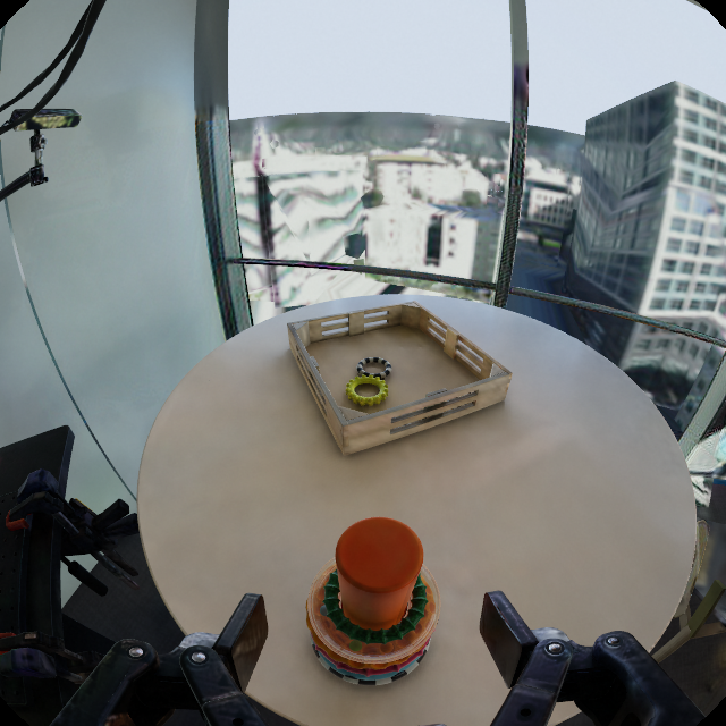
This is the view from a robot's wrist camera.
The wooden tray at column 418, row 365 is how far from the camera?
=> roughly 0.599 m
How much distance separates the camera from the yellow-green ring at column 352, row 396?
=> roughly 0.512 m
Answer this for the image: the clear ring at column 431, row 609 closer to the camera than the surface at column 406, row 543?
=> no
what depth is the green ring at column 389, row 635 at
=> roughly 0.144 m
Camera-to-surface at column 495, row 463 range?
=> roughly 0.413 m
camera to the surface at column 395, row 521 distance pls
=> roughly 0.147 m
